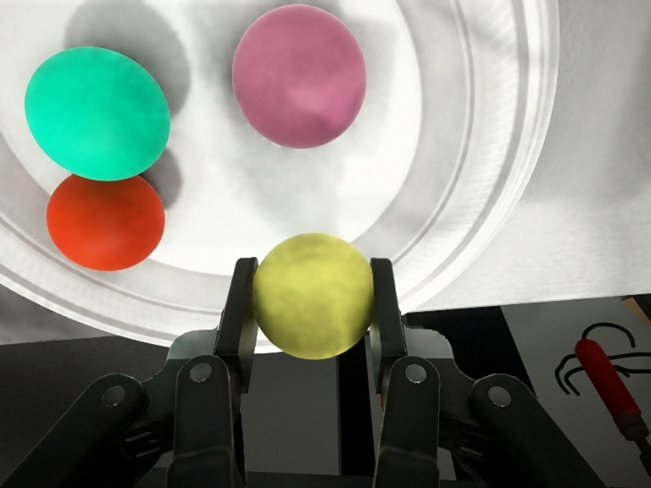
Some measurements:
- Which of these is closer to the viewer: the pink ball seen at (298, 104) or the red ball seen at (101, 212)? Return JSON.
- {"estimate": "pink ball"}
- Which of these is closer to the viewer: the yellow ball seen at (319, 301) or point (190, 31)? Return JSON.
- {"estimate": "yellow ball seen at (319, 301)"}
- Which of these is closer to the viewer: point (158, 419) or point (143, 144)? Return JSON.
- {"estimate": "point (158, 419)"}
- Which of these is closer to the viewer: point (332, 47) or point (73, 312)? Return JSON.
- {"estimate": "point (332, 47)"}
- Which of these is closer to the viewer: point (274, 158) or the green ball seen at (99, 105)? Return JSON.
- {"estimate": "green ball seen at (99, 105)"}
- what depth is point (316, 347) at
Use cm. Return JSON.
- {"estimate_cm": 12.0}
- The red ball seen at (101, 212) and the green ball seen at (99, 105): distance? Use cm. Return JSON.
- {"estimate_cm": 4.1}
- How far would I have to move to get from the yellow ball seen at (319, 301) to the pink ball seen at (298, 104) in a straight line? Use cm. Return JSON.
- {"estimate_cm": 5.3}
